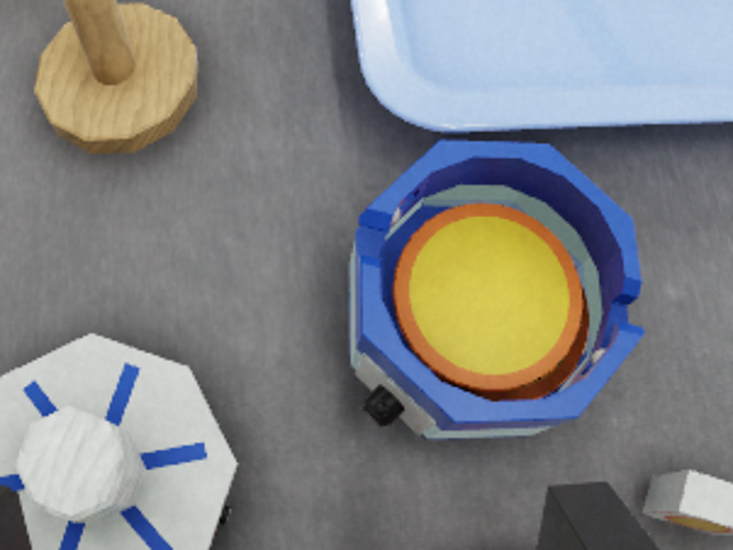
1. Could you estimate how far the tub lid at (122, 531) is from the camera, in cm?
Close to 19.9 cm.
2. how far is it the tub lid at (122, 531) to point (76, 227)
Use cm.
Estimated: 10.3 cm.
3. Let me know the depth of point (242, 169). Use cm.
25.4 cm.
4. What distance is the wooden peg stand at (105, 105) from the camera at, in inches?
It's about 9.6 in away.
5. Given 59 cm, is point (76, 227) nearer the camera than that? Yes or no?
Yes.
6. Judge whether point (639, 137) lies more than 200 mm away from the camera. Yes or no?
Yes.
